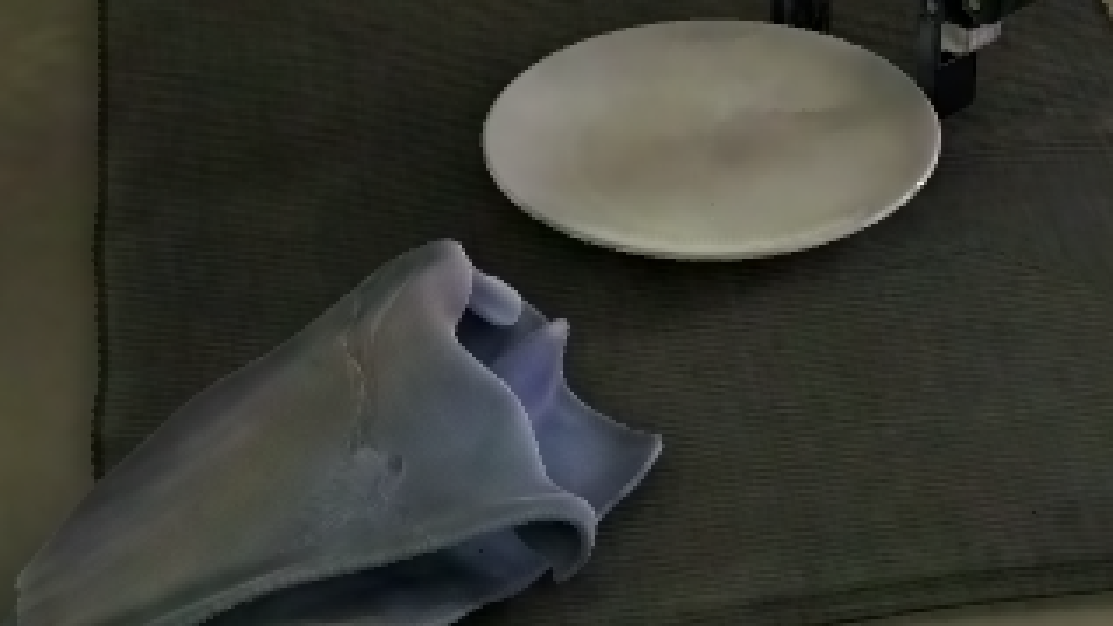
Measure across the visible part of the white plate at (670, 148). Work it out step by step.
Actual span ≈ 14.0 cm
Opposite edges: (483, 141), (941, 141)
Span in pixels = 941 − 483 = 458 px
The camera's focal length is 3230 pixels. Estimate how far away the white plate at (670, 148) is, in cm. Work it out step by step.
Depth = focal length × actual span / span in pixels = 3230 × 14.0 / 458 = 98.7 cm
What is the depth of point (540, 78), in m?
1.018
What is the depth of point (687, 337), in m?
0.940
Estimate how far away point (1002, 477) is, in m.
0.894
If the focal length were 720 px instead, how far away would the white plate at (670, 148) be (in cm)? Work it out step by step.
Depth = focal length × actual span / span in pixels = 720 × 14.0 / 458 = 22.0 cm
